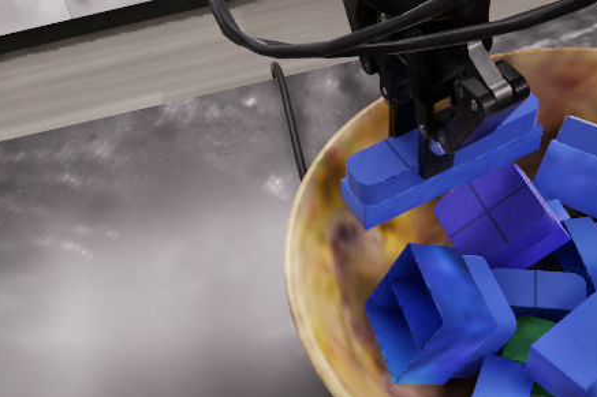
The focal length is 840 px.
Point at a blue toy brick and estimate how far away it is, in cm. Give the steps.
Pixel: (422, 306)
Opposite edges: (411, 242), (465, 377)
Apparent size = √((465 − 411)² + (377 − 242)²) = 145 px
Real size ≈ 9.4 cm
Depth = focal length × real size / apparent size = 840 × 9.4 / 145 = 54.5 cm
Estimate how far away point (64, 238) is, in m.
0.673
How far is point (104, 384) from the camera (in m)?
0.587
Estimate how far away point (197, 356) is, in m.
0.588
